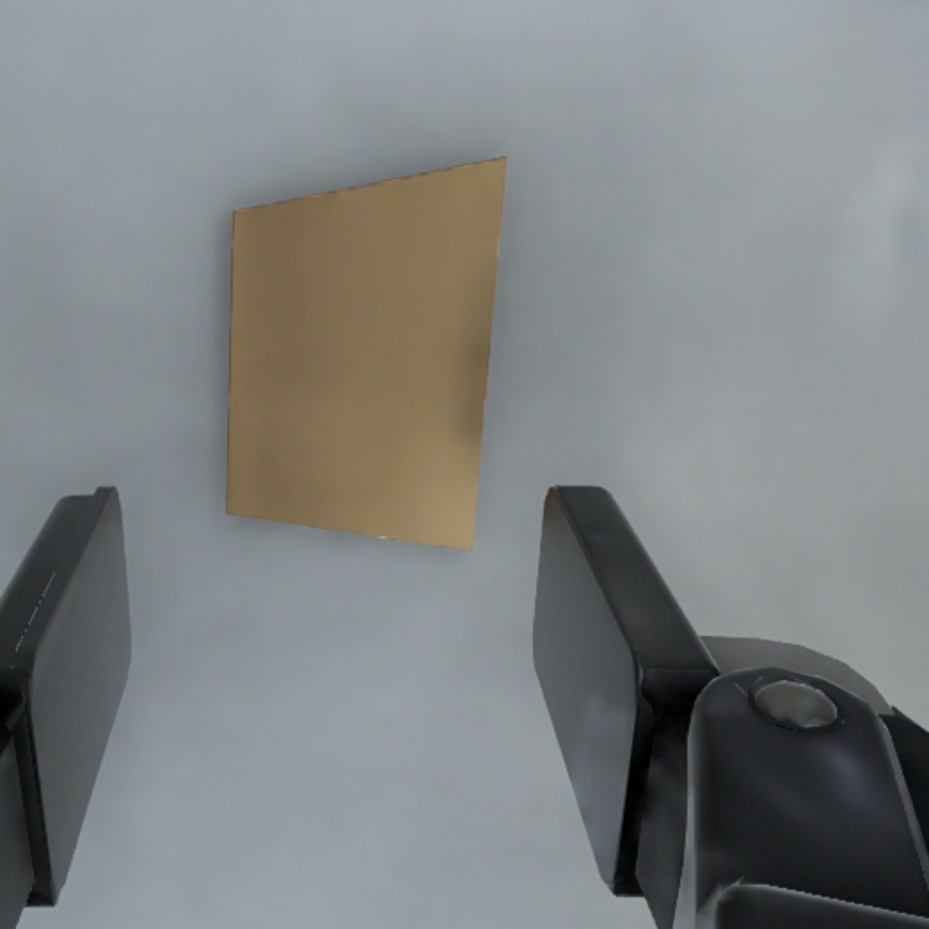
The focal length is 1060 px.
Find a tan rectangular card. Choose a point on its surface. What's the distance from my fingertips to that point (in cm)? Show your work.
Where the fingertips would meet: pixel (331, 567), depth: about 11.5 cm
Tan rectangular card: pixel (341, 267), depth: about 12.7 cm
Forward = object depth - fingertip depth = 12.7 - 11.5 = 1.2 cm
Right of the fingertips: about 0.1 cm
Down from the fingertips: about -3.5 cm
Straight-line distance = sqrt(forward^2 + right^2 + down^2) = sqrt(1.2^2 + 0.1^2 + (-3.5)^2) = 3.7 cm
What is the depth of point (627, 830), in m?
0.080
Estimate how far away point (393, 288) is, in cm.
12.8
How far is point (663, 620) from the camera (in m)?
0.081
